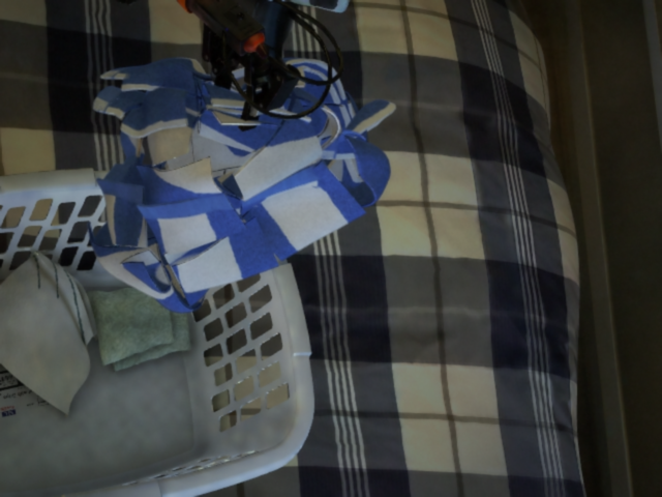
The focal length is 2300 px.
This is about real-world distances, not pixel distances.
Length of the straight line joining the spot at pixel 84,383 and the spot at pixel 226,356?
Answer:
0.6 feet
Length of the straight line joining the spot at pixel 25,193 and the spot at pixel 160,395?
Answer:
1.3 feet
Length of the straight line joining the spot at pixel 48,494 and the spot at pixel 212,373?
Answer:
0.9 feet
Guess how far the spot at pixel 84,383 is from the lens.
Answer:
10.1 feet
